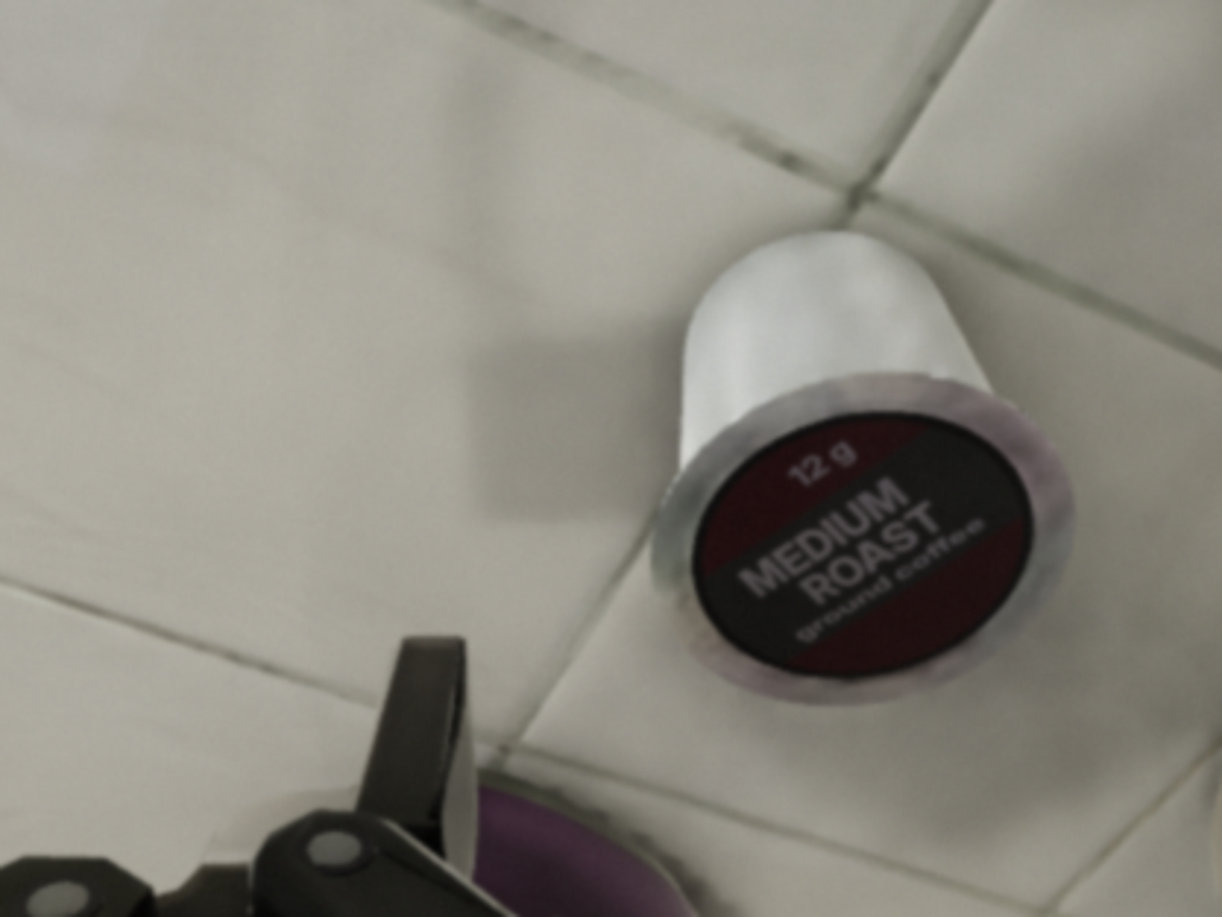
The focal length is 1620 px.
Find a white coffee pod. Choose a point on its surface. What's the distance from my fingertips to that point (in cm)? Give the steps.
Where the fingertips would meet: pixel (845, 680), depth ≈ 17.3 cm
White coffee pod: pixel (810, 443), depth ≈ 17.9 cm
Ahead = object depth - fingertip depth = 17.9 - 17.3 = 0.6 cm
Right of the fingertips ≈ -0.3 cm
Down from the fingertips ≈ -2.6 cm
Straight-line distance = √(ahead² + right² + down²) = √(0.6² + (-0.3)² + (-2.6)²) = 2.7 cm
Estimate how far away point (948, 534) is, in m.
0.19
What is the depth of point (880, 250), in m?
0.21
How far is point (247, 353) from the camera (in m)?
0.22
